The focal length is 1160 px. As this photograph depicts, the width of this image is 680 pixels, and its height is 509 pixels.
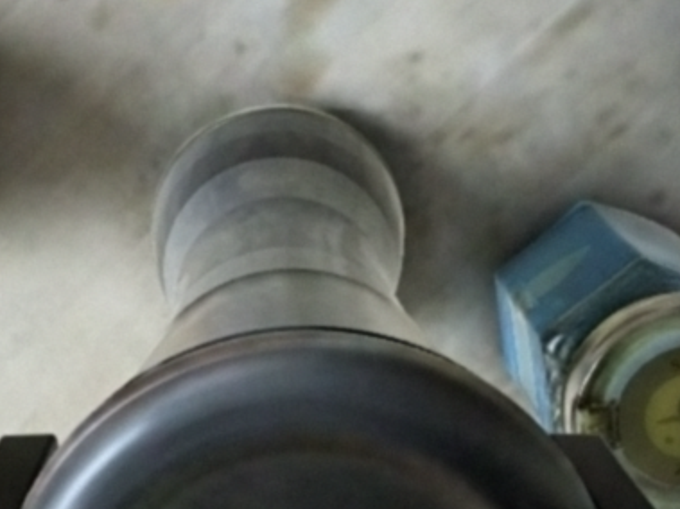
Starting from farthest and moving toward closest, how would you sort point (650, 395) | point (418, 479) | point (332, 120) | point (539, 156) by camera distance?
1. point (539, 156)
2. point (332, 120)
3. point (650, 395)
4. point (418, 479)

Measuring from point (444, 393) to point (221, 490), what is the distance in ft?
0.08

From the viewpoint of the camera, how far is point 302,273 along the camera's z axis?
0.556 feet

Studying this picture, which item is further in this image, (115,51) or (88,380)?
(88,380)

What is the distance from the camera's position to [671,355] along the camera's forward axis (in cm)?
25.0

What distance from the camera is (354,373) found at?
0.376 feet

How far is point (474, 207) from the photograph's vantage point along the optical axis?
1.050ft

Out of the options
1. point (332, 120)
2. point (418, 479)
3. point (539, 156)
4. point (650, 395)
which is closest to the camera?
point (418, 479)

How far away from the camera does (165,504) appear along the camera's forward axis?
4.59 inches

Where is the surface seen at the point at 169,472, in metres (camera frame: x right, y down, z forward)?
(-0.017, 0.022, 0.115)

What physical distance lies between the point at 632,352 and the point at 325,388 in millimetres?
148

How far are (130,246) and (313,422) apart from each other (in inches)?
8.26

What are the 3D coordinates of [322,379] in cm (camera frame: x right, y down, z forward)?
(-0.2, 1.2, 11.4)

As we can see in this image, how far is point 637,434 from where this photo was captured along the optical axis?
0.25m

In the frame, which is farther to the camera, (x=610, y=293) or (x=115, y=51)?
(x=115, y=51)

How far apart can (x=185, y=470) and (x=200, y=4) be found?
8.14 inches

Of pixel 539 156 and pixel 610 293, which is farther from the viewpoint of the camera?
pixel 539 156

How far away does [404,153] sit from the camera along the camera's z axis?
0.32 meters

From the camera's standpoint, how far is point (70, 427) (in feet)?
1.08

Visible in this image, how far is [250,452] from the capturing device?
0.12 meters

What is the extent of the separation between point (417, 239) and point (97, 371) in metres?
0.10

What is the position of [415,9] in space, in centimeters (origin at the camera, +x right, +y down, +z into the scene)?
(2.0, -6.4, 30.6)

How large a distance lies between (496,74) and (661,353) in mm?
96
